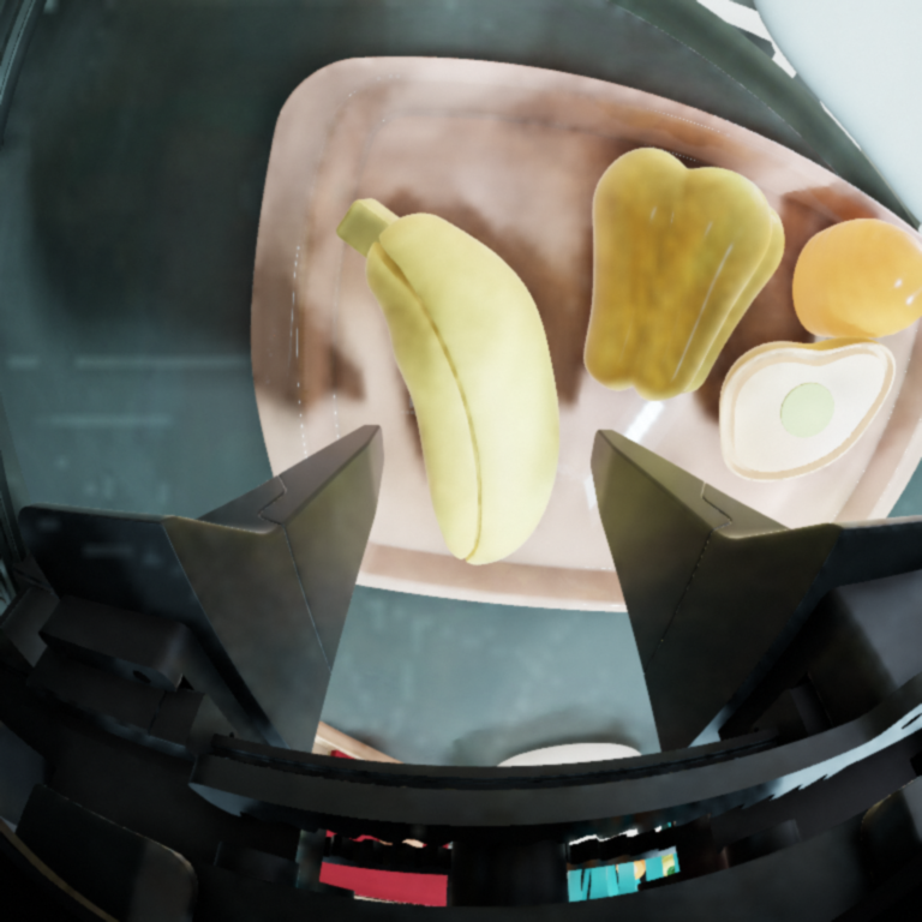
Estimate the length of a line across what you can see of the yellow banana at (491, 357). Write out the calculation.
True size ≈ 2.9 cm
Opposite edges: (406, 387), (546, 338)
Size in the image = √((546 - 406)² + (387 - 338)²) = 148 px
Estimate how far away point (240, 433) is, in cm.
13.0
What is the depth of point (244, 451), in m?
0.13
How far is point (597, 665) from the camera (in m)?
0.19
